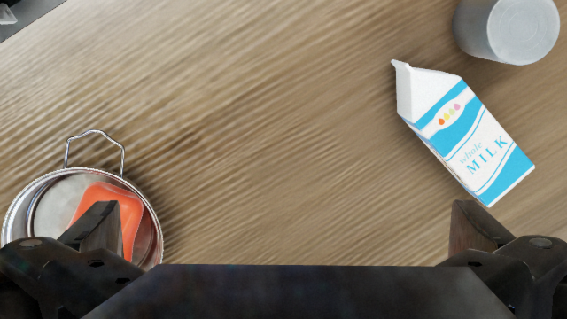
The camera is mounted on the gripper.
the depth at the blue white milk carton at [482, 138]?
410 millimeters
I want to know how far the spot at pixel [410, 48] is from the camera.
434 millimeters
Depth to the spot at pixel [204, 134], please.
437 millimeters
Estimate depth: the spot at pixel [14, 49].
416 millimeters
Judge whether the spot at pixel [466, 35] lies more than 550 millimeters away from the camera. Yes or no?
No
